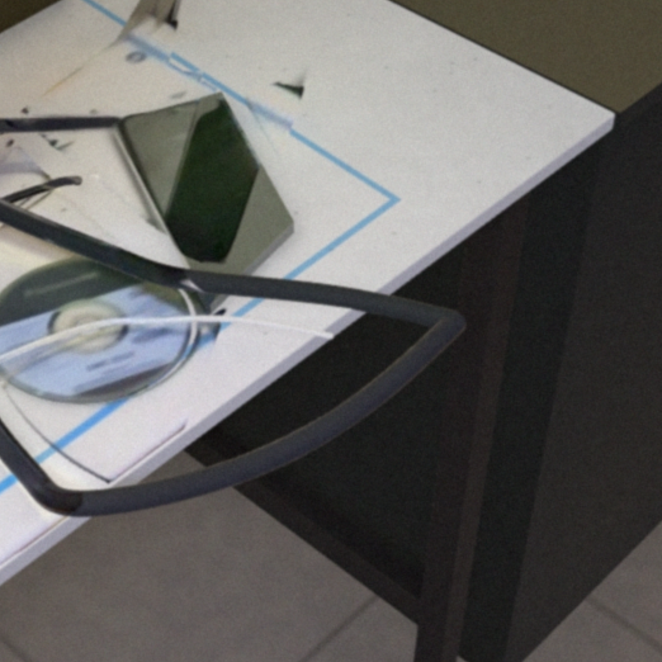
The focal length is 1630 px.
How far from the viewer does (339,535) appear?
60.04 inches

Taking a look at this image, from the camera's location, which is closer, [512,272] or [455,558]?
[512,272]

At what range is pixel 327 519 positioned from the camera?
153.9 cm

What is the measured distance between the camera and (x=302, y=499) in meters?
1.555

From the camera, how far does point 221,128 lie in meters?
1.066

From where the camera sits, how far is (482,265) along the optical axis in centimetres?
116.7

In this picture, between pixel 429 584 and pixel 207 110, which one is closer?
pixel 207 110

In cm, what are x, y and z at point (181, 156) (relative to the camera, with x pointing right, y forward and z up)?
(-9.6, 104.6, 11.2)

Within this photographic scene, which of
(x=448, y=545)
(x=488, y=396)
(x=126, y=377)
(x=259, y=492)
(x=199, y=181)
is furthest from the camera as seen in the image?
(x=259, y=492)

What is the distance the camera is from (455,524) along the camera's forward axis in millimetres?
1363

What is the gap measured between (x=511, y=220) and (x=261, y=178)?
0.201 m

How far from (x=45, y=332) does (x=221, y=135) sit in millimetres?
204

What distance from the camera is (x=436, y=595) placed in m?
1.442

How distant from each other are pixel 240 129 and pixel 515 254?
0.232 meters

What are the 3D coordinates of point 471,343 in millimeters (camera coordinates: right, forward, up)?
(105, 1222, -9)

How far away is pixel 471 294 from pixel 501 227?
78 millimetres

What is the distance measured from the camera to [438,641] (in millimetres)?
1481

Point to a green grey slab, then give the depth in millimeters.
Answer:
(211, 204), 1012 millimeters
